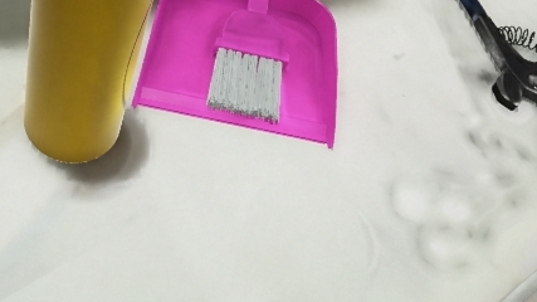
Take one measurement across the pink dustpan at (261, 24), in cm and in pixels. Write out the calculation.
True size ≈ 12.7 cm
Opposite edges: (158, 3), (336, 40)
Size in the image = √((336 - 158)² + (40 - 3)²) = 182 px
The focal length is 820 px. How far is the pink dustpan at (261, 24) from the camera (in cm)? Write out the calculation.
Depth = focal length × true size / size in the image = 820 × 12.7 / 182 = 57.2 cm
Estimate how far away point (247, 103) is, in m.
0.541
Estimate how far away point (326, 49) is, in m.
0.578
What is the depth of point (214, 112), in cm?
54.2
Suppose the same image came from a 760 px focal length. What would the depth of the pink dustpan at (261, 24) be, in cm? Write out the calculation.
Depth = focal length × true size / size in the image = 760 × 12.7 / 182 = 53.0 cm
